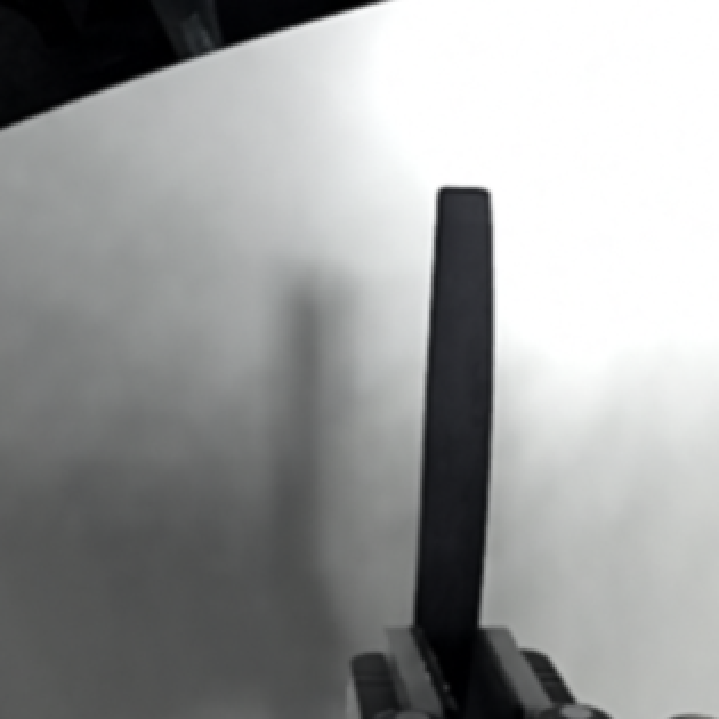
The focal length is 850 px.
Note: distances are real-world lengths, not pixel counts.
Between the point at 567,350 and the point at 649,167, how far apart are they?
0.173 ft

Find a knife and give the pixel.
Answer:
(457, 332)

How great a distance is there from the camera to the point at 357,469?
212mm

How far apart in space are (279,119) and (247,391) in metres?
0.07

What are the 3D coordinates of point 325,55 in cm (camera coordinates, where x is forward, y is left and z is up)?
(20.3, 0.7, 7.6)

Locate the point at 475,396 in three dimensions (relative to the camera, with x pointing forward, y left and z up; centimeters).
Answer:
(15.1, -2.1, -0.6)

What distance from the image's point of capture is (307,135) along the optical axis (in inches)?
8.04

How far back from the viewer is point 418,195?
0.21m

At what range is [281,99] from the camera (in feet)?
0.67

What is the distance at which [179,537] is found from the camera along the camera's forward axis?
21.0 cm

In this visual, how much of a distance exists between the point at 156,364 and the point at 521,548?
10.5cm

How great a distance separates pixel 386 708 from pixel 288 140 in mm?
135

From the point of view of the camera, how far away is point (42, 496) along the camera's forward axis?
20.7 centimetres

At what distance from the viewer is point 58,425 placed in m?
0.20

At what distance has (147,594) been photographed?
21.1 centimetres
